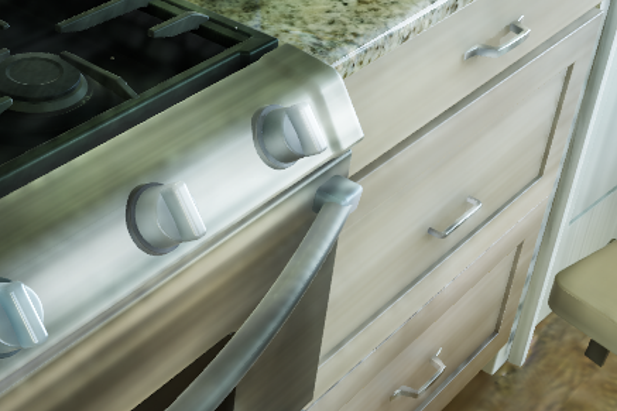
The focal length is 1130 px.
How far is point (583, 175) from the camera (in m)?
1.927
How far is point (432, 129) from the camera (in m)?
1.237
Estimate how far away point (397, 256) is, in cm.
133.2
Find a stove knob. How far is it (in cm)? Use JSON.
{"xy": [165, 222], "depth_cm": 74.4}
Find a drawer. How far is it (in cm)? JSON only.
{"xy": [435, 335], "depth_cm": 157.1}
